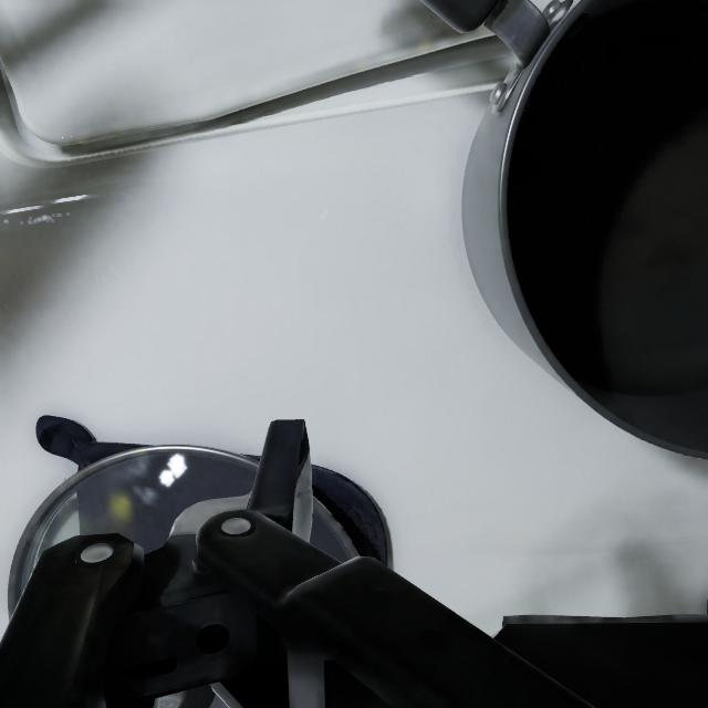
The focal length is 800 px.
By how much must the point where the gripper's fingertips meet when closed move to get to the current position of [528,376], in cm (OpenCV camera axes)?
(5.3, -0.6, 23.5)

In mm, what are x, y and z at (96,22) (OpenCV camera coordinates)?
(-134, -172, 418)

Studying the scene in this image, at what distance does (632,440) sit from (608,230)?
4.30 inches

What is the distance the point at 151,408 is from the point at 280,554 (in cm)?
31.4

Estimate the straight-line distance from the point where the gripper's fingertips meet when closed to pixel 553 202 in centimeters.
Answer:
23.7

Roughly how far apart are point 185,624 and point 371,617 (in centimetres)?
3.3

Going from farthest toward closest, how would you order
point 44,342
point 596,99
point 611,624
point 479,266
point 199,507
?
point 44,342 > point 596,99 > point 479,266 > point 199,507 > point 611,624

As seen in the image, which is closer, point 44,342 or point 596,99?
point 596,99

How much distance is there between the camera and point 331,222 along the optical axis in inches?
15.42

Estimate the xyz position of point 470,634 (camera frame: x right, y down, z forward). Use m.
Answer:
(0.012, 0.029, 0.084)

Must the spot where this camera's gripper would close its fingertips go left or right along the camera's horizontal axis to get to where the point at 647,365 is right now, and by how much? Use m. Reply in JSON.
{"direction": "right", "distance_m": 0.110}

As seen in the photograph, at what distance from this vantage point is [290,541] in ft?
0.359

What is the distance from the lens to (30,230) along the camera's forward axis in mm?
391

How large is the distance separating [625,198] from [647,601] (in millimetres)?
212

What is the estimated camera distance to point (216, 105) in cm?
39.7

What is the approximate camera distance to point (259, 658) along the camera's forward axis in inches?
4.55

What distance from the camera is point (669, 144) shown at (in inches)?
14.89

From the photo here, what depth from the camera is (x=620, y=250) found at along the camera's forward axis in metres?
0.386

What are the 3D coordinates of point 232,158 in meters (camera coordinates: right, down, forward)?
(-0.059, -0.094, 0.389)

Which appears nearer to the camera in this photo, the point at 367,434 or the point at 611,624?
the point at 611,624

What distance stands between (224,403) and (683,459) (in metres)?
0.237

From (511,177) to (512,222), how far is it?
2.1 centimetres

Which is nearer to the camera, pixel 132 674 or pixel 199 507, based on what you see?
pixel 132 674

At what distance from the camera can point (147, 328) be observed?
15.73 inches

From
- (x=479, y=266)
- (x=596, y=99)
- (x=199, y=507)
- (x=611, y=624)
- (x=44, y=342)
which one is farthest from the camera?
(x=44, y=342)

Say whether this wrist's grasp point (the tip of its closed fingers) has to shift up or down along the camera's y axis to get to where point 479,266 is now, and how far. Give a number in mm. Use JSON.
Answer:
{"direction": "up", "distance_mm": 54}

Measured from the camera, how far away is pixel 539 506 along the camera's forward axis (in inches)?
16.45
